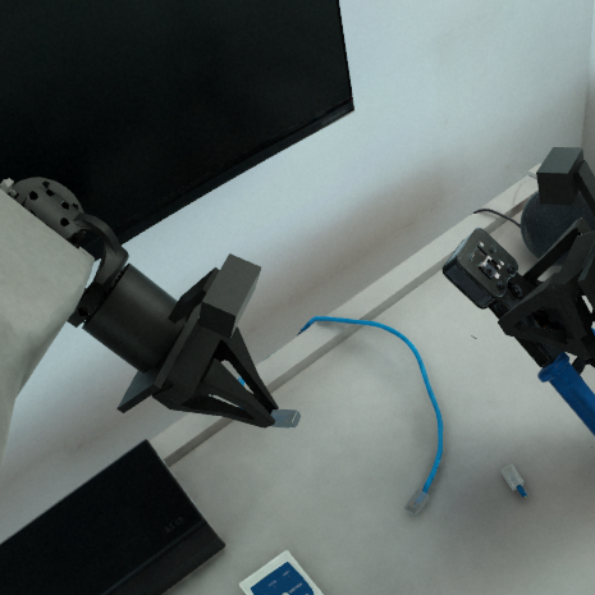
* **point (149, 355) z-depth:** 17.1 in.
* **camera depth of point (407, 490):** 22.5 in.
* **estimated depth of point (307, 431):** 25.1 in.
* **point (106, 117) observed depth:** 20.4 in.
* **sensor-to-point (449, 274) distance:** 19.5 in.
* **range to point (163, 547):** 20.3 in.
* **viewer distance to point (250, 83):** 22.9 in.
